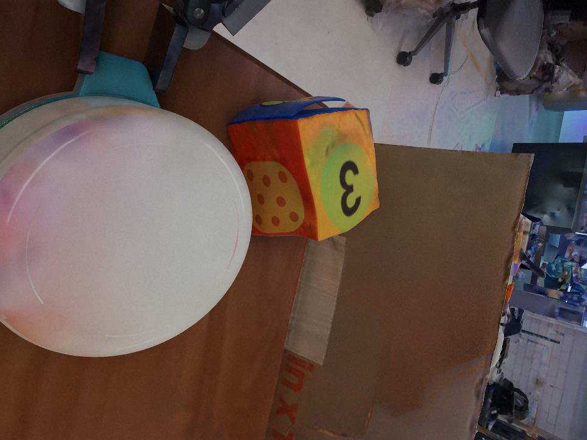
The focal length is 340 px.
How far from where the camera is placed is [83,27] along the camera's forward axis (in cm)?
14.3

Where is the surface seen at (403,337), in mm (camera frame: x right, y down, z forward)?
(98, 104, 296)

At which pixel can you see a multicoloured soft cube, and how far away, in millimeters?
(327, 170), 211 millimeters

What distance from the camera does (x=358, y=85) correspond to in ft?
5.041

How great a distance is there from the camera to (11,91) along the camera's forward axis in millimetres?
167

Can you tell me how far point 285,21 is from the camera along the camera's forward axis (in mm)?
1203

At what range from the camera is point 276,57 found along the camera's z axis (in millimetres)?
1200

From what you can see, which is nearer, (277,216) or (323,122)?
(323,122)

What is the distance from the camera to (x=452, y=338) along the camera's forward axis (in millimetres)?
273

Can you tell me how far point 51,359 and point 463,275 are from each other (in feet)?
0.949

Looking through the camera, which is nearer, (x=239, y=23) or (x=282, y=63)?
(x=239, y=23)

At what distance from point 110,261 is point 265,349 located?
0.668 feet

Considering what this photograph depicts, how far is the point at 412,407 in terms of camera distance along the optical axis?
0.932 feet

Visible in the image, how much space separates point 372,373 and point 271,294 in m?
0.117

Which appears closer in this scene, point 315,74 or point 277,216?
point 277,216

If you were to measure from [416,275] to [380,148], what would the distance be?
127mm

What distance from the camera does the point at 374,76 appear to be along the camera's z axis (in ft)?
5.290

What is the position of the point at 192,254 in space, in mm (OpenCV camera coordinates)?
(-50, 17, 170)
